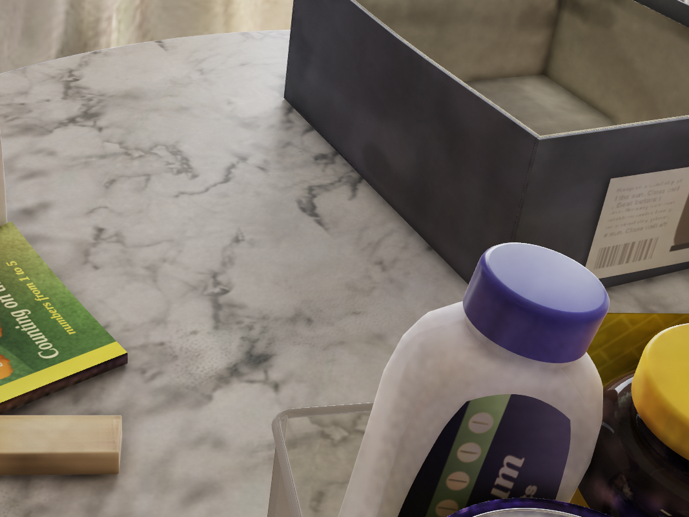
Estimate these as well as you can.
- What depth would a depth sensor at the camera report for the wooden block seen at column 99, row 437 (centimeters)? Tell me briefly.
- 44.0 centimetres or so.
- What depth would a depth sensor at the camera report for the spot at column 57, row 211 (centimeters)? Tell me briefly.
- 61.5 centimetres or so.
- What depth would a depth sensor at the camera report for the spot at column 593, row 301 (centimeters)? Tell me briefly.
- 26.7 centimetres or so.
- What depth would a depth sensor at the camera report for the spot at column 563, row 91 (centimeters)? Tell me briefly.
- 87.1 centimetres or so.
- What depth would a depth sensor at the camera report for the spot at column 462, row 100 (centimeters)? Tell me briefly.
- 56.9 centimetres or so.
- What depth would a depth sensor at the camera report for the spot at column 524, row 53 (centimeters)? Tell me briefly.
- 87.7 centimetres or so.
